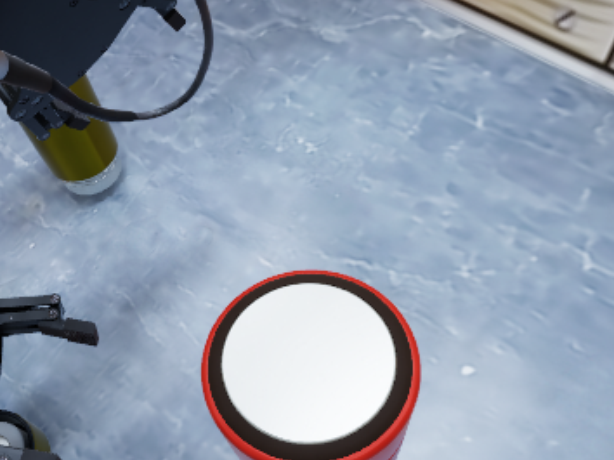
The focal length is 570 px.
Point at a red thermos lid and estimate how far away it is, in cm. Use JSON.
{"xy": [328, 370], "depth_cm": 16.4}
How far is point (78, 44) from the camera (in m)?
0.254
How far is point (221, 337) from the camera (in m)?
0.176
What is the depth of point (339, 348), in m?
0.167
